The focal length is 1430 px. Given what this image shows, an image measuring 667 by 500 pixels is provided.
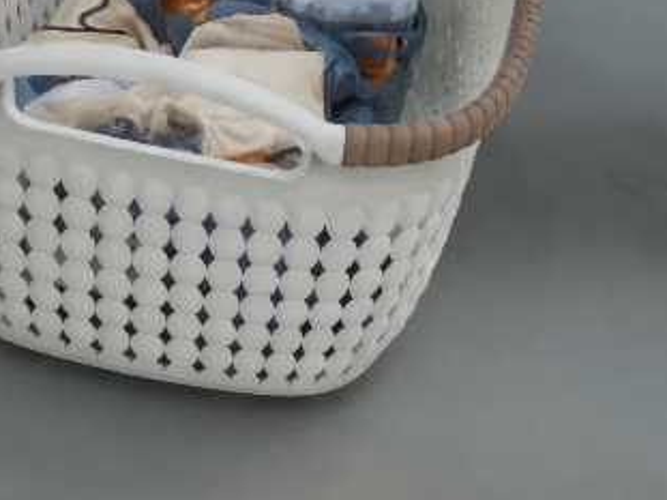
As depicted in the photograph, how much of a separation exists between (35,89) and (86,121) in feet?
0.346

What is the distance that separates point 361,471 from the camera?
556 mm

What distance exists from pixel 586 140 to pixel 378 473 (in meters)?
0.264

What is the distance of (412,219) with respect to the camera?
505 mm

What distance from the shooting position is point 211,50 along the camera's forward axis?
57.4 centimetres

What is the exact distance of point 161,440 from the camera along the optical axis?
0.555 metres

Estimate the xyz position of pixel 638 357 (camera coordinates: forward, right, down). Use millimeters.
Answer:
(624, 135, 48)

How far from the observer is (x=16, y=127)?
18.90 inches

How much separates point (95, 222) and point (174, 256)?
0.029 m

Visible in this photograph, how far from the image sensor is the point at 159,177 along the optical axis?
0.485 m

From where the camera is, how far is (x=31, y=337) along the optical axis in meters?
0.564

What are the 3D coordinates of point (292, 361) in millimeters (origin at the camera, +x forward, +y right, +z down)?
(548, -15, 42)

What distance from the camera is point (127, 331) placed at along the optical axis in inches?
21.70

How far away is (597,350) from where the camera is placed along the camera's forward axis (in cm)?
62.4

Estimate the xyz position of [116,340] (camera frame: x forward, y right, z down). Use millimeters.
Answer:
(548, -80, 33)
